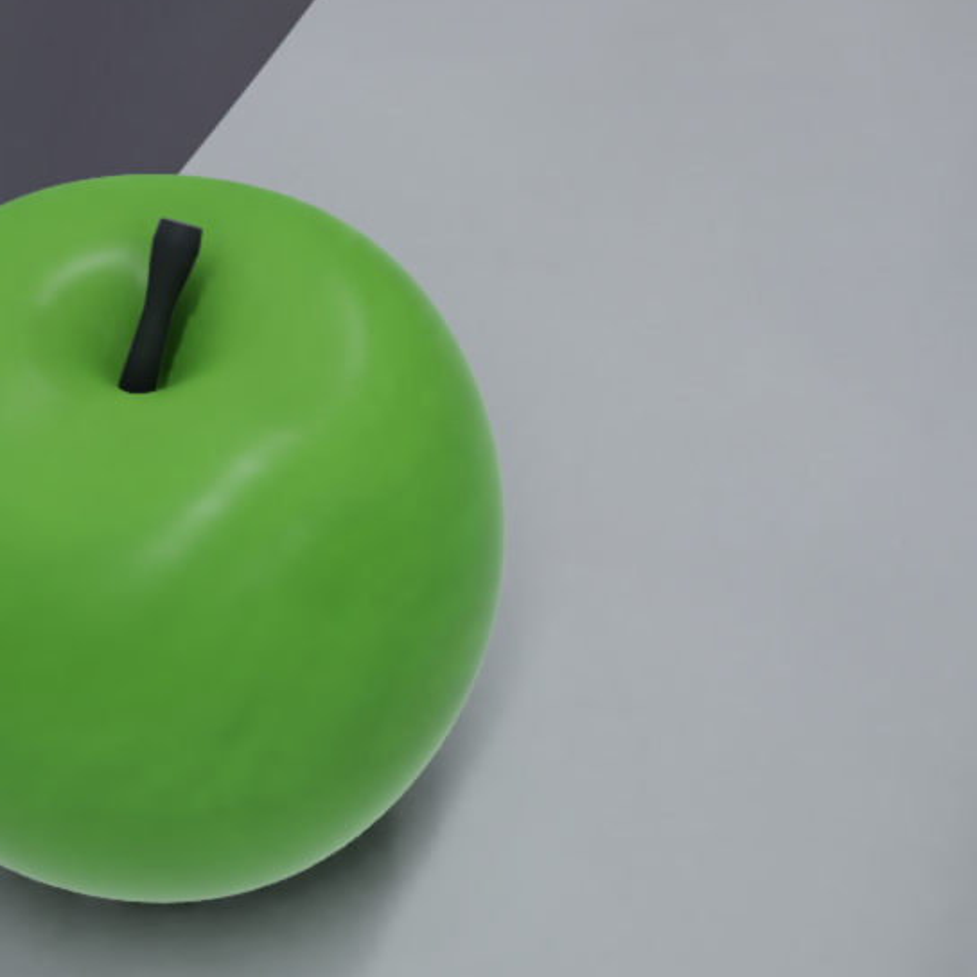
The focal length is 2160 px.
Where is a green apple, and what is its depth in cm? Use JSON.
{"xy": [207, 537], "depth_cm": 20.7}
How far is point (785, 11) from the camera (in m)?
0.399
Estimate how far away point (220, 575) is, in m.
0.207
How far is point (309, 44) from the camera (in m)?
0.389
